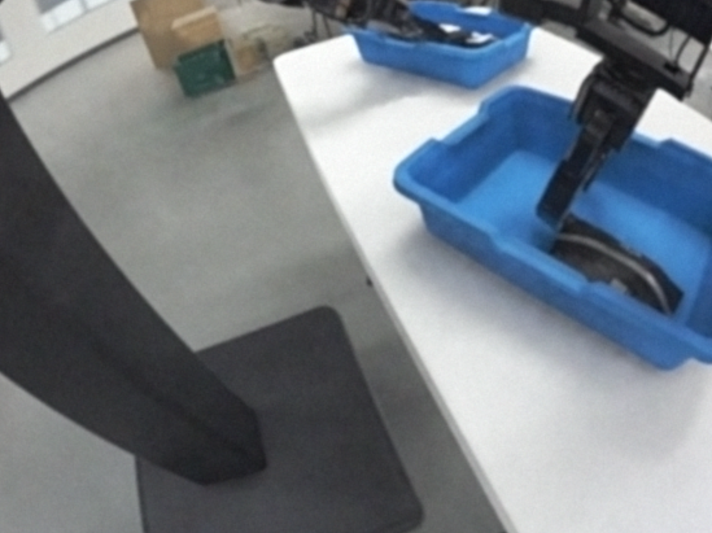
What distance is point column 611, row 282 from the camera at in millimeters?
284
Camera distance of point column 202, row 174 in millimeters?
2024
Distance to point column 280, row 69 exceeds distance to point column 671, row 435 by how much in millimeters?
566
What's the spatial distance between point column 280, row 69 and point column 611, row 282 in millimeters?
766
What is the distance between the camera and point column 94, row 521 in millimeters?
911
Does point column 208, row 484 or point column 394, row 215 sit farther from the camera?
point column 208, row 484
